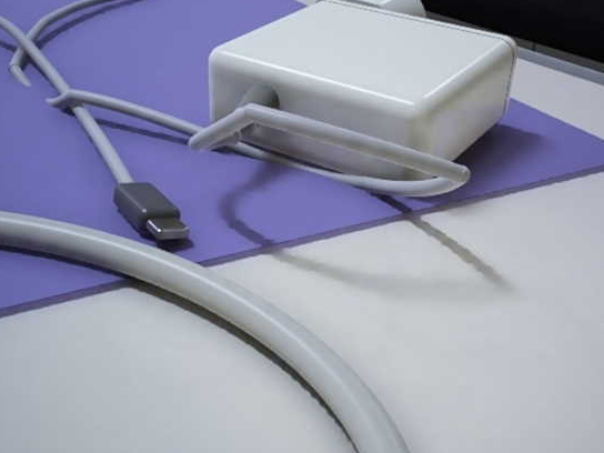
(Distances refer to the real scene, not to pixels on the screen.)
point-to-point distance the point at (400, 203)–the point at (21, 333) - 0.101 metres
direct distance the point at (510, 139)–the white charger cable at pixel (130, 195) - 0.126 metres
viewer distance to the white charger cable at pixel (130, 195) - 0.196 metres
